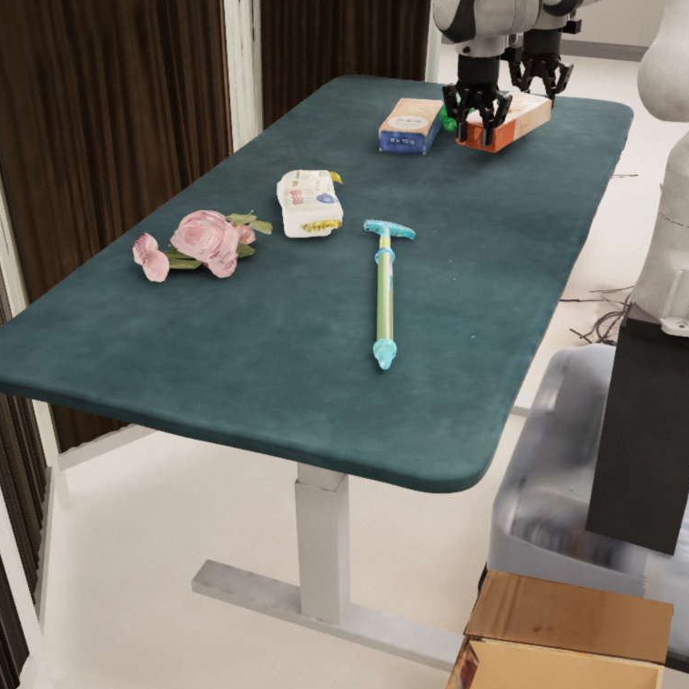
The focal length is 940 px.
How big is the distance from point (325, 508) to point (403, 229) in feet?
1.625

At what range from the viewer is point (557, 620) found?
1.321m

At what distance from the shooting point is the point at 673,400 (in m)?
1.341

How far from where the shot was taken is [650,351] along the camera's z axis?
131.8 centimetres

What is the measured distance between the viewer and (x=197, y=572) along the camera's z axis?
1889 mm

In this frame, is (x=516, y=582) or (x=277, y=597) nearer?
(x=516, y=582)

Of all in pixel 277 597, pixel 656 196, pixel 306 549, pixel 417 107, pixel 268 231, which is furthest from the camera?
pixel 656 196

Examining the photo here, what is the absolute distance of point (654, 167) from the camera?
3724mm

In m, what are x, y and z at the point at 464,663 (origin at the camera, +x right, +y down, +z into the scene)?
(0.163, 0.431, 1.269)

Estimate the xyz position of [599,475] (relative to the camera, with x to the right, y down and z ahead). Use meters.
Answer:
(0.398, 0.204, 1.463)

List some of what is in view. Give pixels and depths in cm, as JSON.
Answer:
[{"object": "pink artificial flowers", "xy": [208, 229], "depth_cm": 139.4}]

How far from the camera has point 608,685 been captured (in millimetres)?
1283

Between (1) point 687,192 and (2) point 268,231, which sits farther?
(2) point 268,231

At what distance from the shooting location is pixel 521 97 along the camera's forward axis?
6.228ft

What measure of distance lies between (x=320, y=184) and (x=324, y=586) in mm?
731

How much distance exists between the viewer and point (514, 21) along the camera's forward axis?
60.03 inches

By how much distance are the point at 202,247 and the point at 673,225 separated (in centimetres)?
66.9

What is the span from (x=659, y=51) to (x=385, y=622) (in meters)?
1.140
